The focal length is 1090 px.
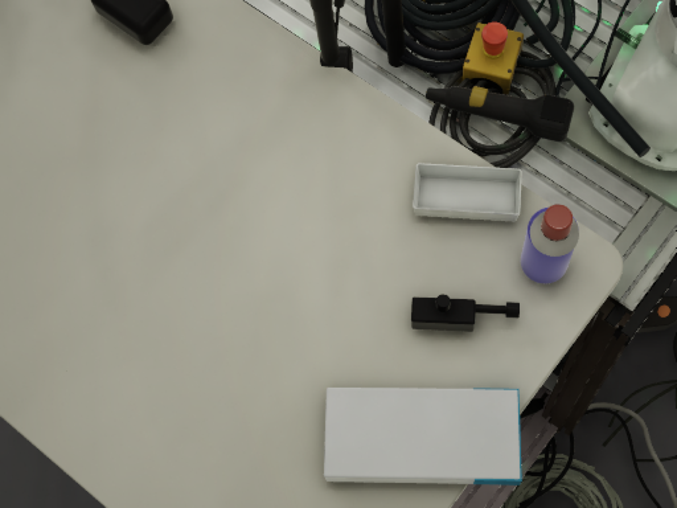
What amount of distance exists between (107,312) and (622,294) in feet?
2.070

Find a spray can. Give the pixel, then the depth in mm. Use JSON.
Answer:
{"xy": [553, 237], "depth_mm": 1159}

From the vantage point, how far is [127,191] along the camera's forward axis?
1361 millimetres

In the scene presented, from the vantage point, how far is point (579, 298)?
126.8cm

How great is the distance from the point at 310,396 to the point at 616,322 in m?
0.406

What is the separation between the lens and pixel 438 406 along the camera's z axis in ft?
3.940

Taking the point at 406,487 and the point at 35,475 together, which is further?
the point at 35,475

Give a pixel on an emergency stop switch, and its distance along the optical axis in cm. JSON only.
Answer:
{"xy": [497, 62], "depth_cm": 142.8}

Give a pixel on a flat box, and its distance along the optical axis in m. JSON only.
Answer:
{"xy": [377, 445], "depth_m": 1.191}

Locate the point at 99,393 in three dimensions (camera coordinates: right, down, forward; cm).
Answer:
(-27.8, 16.3, 127.2)

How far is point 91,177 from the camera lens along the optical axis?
137.1cm

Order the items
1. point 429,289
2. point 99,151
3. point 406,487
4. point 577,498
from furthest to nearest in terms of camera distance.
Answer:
point 577,498 → point 99,151 → point 429,289 → point 406,487

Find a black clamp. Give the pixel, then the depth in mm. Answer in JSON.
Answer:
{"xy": [446, 314], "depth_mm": 1237}

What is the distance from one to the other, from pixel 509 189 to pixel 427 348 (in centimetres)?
22.1

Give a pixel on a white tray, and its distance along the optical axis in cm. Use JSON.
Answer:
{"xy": [446, 187], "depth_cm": 132.6}

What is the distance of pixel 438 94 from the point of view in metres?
1.420

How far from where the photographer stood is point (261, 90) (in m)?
1.396

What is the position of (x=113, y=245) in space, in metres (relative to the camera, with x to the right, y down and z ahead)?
(-0.276, -0.011, 1.337)

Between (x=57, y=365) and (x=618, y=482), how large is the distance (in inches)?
45.37

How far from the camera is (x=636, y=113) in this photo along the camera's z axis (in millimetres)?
1354

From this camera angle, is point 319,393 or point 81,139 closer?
point 319,393

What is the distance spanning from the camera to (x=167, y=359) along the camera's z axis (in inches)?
50.41
